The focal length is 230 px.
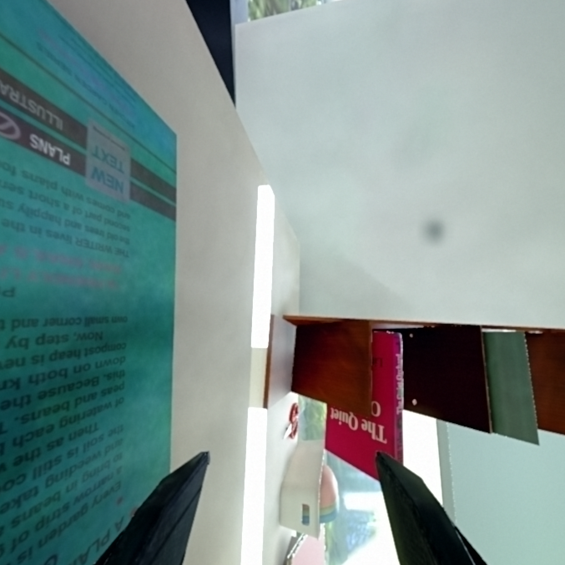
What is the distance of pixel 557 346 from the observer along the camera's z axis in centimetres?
37.1

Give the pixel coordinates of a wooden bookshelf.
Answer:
(316,360)

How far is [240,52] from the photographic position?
4.257 feet

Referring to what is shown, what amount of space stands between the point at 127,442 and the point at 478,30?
173.7 cm

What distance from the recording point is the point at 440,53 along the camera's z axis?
105.2 centimetres

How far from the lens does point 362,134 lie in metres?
1.093

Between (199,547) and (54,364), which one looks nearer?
(54,364)

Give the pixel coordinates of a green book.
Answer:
[504,403]

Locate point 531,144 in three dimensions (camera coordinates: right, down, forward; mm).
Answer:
(1004, -547, 904)

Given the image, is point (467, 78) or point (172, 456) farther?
point (467, 78)

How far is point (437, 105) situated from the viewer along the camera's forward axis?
102.8 cm

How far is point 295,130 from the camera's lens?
1182mm

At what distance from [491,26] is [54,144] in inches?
66.61

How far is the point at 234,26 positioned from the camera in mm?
1300

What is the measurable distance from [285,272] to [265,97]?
3.613 feet

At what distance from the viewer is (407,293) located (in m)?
0.915

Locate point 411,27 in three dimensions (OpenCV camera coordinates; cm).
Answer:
(59.0, -114.4, 109.1)

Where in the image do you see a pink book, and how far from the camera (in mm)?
[359,451], 381 mm

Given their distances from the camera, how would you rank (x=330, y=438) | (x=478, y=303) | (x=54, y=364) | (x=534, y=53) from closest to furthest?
(x=54, y=364) < (x=330, y=438) < (x=478, y=303) < (x=534, y=53)

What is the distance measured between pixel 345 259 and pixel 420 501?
99.2 centimetres

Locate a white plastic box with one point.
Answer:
(299, 486)
